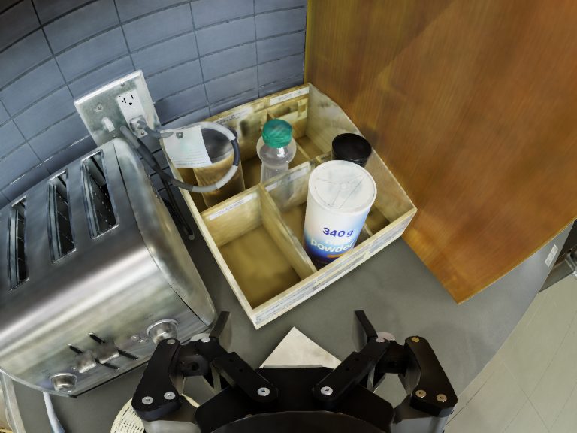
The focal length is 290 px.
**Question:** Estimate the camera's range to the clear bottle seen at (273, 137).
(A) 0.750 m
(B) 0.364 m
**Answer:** (B)

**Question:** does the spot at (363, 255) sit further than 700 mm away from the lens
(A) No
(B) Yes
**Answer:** (A)

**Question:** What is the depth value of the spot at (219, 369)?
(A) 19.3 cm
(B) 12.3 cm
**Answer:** (B)

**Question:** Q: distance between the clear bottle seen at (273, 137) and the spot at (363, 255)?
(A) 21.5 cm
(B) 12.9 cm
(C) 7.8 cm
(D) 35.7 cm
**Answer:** (A)

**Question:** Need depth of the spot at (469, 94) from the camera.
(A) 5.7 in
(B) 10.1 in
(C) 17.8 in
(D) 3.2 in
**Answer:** (B)

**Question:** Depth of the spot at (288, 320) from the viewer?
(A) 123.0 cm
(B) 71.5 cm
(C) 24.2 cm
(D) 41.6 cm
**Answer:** (D)

